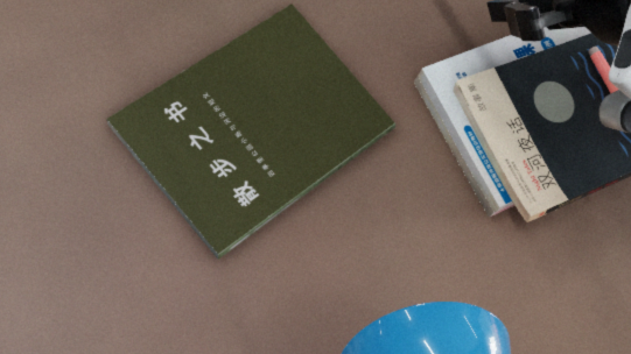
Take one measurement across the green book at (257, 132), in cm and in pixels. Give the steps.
True size ≈ 17.4 cm
Edge pixels: (202, 59), (304, 194)
Size in pixels = √((304 - 202)² + (194 - 59)²) = 169 px
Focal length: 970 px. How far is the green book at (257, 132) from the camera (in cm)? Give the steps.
Distance from the camera = focal length × true size / size in pixels = 970 × 17.4 / 169 = 99.9 cm
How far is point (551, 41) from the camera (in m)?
1.089
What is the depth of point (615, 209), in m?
1.074
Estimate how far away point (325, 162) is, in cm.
98.2
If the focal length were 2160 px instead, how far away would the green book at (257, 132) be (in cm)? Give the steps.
Distance from the camera = focal length × true size / size in pixels = 2160 × 17.4 / 169 = 222.4 cm
